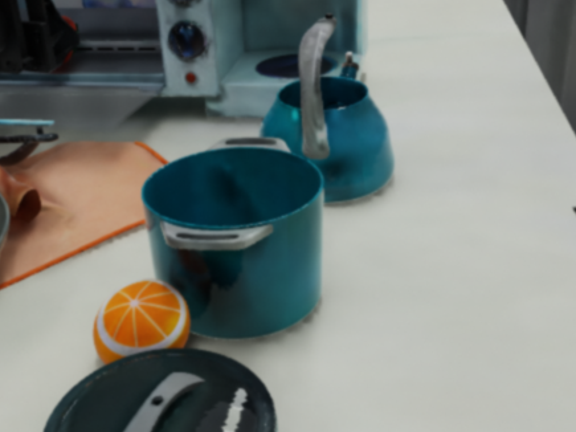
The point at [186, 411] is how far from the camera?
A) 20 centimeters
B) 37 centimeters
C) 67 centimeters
B)
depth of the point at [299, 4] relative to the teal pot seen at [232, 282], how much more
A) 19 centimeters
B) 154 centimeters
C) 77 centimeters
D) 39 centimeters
D)
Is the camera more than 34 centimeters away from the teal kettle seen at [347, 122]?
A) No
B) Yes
B)
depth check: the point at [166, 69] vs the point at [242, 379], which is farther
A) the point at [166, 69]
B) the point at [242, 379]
A)
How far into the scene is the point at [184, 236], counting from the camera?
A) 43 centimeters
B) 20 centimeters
A)
